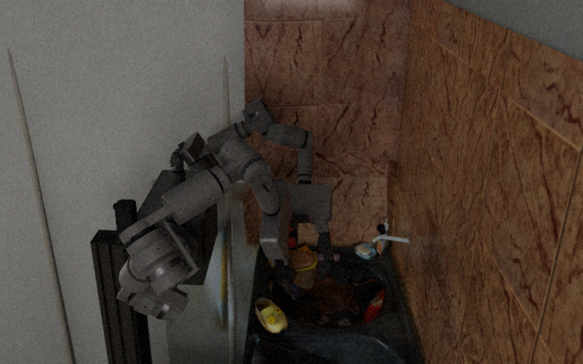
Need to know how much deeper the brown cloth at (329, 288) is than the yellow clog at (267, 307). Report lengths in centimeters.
30
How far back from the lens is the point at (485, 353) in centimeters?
113
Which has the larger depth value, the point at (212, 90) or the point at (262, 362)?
point at (212, 90)
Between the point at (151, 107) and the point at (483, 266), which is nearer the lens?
point at (483, 266)
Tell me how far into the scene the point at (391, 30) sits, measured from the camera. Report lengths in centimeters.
194
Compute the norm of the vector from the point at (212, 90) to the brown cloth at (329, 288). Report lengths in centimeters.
93
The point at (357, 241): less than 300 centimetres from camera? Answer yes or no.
Yes.
